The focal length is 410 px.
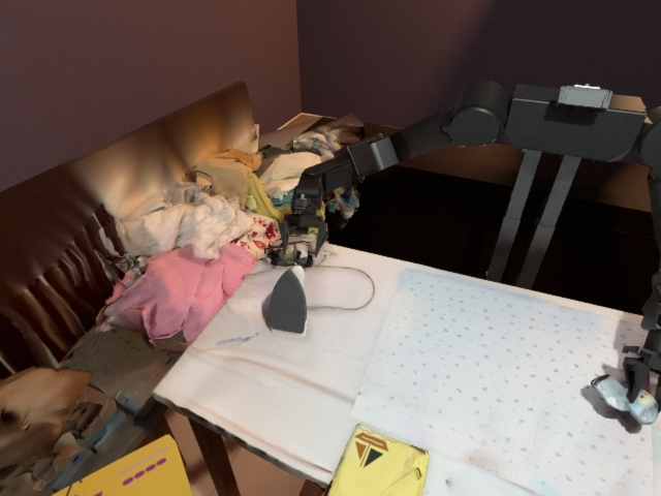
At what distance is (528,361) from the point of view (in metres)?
0.949

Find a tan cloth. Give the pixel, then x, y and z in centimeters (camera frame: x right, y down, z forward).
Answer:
[229, 166], at (-41.1, -33.1, 167.7)

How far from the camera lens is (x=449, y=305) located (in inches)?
42.99

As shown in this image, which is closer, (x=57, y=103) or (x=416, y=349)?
(x=416, y=349)

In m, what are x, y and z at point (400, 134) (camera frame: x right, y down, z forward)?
(0.199, -0.323, 1.175)

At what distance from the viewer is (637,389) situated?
0.763 metres

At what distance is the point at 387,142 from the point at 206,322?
2.602ft

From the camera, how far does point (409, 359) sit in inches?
37.59

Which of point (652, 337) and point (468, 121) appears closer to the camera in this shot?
point (652, 337)

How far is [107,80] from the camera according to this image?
2279 mm

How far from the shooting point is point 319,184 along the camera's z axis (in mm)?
1123

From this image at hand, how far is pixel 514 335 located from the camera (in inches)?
39.75

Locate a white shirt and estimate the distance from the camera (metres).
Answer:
(159, 220), 1.488 metres

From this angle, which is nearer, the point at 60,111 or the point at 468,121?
the point at 468,121

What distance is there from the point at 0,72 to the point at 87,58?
0.443 m

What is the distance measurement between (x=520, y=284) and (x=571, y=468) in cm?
66.6

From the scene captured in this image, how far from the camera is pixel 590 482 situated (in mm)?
739

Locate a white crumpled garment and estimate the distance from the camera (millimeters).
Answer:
(222, 218), 1558 millimeters

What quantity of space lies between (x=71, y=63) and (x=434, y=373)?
2274 mm

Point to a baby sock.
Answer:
(612, 396)

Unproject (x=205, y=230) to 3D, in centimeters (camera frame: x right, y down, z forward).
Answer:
(-45.5, -6.2, 148.8)
